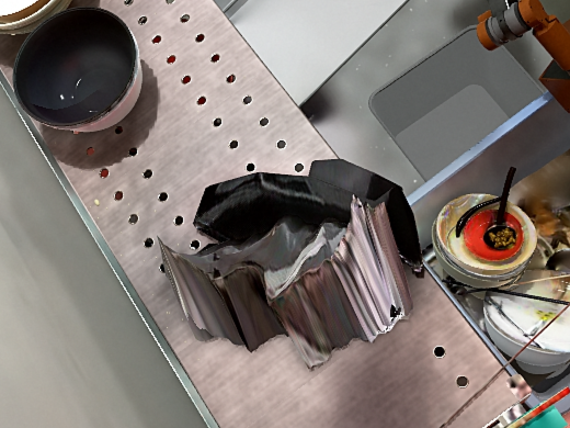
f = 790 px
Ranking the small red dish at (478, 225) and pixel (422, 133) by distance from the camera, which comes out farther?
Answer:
Pixel (422, 133) is farther.
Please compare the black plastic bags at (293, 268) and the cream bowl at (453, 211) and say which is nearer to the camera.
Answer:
That would be the black plastic bags.
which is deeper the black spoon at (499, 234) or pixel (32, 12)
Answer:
The black spoon at (499, 234) lies farther out.
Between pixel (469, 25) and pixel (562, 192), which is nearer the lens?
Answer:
Pixel (562, 192) is the nearer one.
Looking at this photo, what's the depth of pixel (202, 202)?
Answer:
It's 0.89 metres away.
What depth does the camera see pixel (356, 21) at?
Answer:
I'd estimate 1.81 metres.
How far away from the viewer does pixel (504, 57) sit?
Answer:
Approximately 1.69 metres.
